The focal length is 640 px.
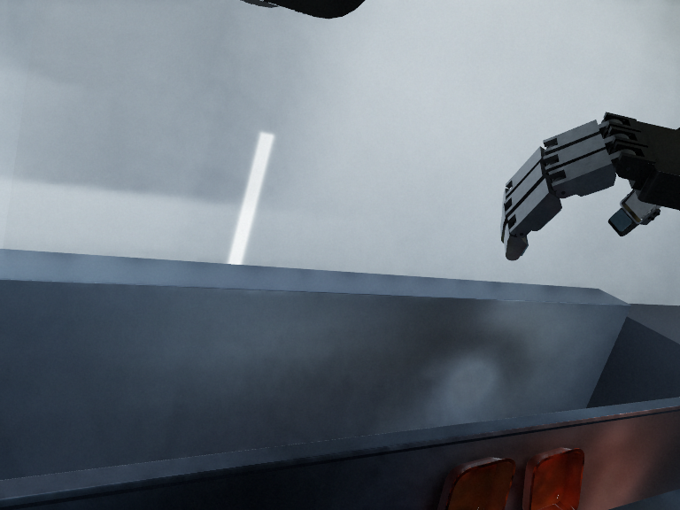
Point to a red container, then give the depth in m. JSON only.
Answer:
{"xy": [544, 469], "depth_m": 1.336}

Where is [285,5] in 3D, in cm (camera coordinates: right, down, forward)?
(-6.8, -30.9, 79.0)

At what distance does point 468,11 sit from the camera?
4.665ft

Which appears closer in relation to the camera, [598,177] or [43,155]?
[598,177]

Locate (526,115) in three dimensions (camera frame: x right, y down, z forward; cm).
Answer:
(48.1, -36.0, 164.4)

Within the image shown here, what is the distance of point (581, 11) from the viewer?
1603mm

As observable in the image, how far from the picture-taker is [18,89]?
3.337 ft

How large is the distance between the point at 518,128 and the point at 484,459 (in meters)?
0.87

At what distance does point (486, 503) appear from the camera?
49.09 inches

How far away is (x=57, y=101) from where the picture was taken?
41.48 inches

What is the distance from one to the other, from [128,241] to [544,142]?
2.722 feet

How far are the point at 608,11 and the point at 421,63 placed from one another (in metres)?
0.61

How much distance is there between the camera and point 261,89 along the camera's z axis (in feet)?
4.05

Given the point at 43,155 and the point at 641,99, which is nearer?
the point at 43,155

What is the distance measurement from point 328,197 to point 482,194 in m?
0.47

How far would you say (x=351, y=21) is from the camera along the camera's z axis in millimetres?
1279

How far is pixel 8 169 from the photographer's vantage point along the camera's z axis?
1.05 m

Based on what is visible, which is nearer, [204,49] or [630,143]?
[630,143]
